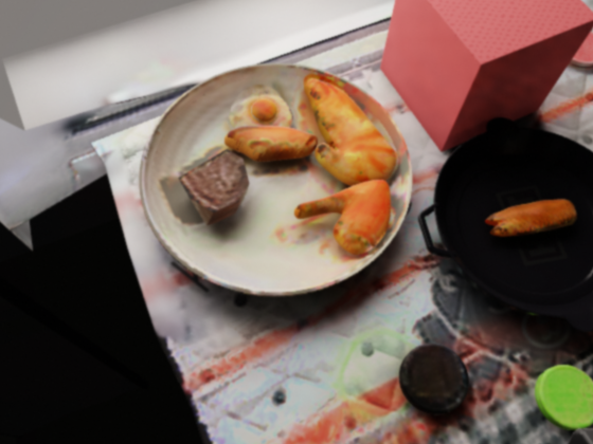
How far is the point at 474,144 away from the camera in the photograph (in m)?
0.399

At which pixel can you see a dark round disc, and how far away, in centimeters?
(425,383), 33.1 centimeters

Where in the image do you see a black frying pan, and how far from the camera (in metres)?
[578,252], 0.375 metres

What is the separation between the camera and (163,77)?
0.476 metres

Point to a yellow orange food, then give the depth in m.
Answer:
(339, 121), 0.398 m

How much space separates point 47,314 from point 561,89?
588 mm

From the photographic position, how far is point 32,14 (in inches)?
18.12

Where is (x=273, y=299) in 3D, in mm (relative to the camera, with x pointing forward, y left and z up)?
(363, 16, -54)

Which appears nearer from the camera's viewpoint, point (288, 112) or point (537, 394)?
point (537, 394)

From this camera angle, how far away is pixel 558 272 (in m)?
0.368

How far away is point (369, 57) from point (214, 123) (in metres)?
0.152

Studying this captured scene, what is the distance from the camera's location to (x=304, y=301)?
1.189 feet

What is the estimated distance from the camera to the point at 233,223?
1.254 ft

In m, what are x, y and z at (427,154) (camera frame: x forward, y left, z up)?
(0.418, -0.105, 0.054)

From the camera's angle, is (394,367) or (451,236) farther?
(451,236)

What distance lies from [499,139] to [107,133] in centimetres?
31.9

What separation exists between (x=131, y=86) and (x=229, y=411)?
29.7 cm

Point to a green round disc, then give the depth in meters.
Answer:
(582,406), 0.325 meters

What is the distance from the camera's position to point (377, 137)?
0.390m

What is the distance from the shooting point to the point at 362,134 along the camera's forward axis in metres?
0.390

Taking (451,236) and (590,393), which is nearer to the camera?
(590,393)
